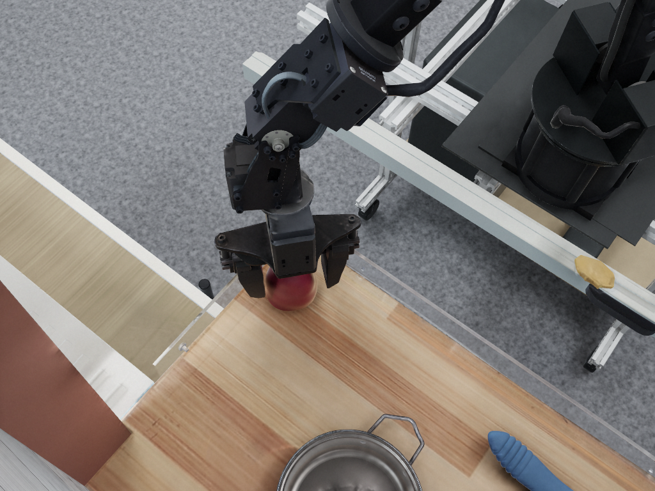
Camera distance of the blue-handled utensil at (515, 463) (m)?
The blue-handled utensil at (515, 463) lies at roughly 0.516 meters from the camera.
For this image, determine the depth of the surface at (538, 79). (Unit: m)
The range from the camera to the surface at (538, 79) is 0.574 meters.
Let me know the depth of the surface at (474, 153). (Unit: m)
The z-distance from the camera to the surface at (474, 153) is 0.649 meters.
Distance from camera: which is greater, the surface at (154, 238) or the surface at (557, 140)?
In terms of distance to the camera, between the surface at (154, 238) and the surface at (557, 140) the larger belongs to the surface at (154, 238).
